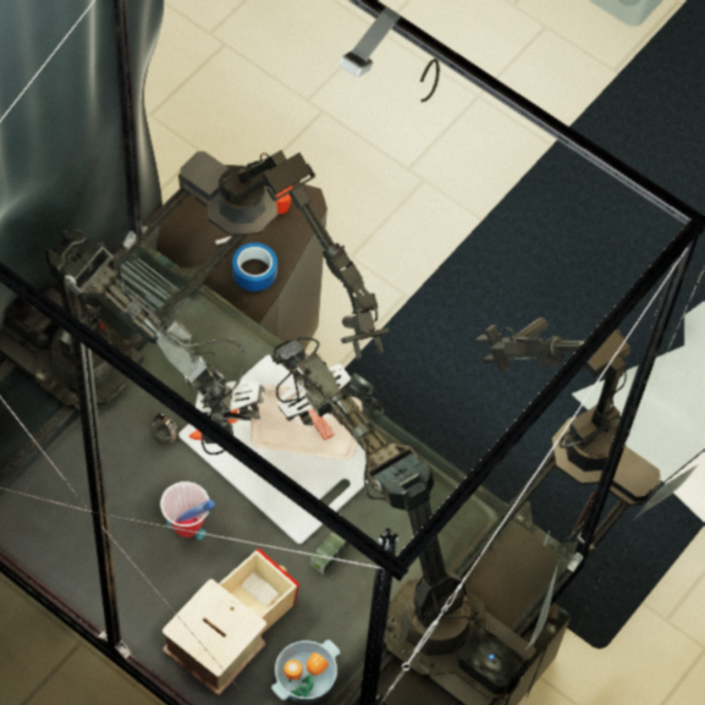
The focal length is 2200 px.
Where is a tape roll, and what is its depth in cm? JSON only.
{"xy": [270, 260], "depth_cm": 500.4}
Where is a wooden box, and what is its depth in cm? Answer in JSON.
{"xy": [209, 628], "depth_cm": 428.7}
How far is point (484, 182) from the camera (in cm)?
585.2
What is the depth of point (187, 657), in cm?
431.6
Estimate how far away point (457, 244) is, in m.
5.756
